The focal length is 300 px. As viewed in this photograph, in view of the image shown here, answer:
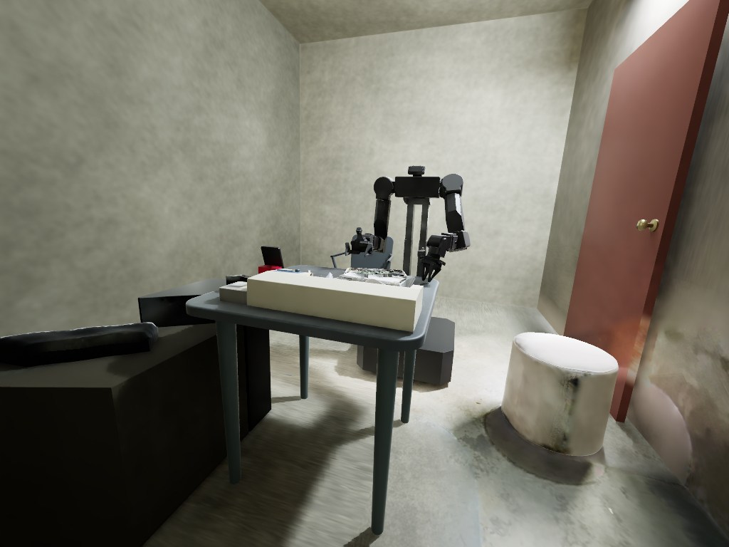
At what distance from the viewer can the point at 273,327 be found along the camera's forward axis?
2.754 ft

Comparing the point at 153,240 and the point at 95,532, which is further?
the point at 153,240

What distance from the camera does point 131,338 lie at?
964 mm

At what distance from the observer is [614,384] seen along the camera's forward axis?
4.267 feet

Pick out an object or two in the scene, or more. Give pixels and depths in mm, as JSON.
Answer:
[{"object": "white round pouffe", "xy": [567, 392], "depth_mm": 1285}]

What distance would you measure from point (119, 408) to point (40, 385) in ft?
0.65

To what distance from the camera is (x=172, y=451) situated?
3.273 ft

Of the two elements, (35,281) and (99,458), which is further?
(35,281)

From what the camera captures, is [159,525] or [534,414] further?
[534,414]

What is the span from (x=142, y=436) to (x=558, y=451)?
5.301 ft

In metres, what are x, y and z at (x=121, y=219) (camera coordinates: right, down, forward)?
(-1.556, -0.349, 1.921)

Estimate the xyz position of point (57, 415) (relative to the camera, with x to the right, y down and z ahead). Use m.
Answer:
(-0.819, 0.378, 0.800)

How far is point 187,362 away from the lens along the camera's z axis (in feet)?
3.35

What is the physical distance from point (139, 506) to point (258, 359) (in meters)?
0.61

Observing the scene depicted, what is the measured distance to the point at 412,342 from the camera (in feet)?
2.46

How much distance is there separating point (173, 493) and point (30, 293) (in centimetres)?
134.9

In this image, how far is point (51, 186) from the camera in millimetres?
1577

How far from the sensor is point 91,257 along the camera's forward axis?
178.3 cm
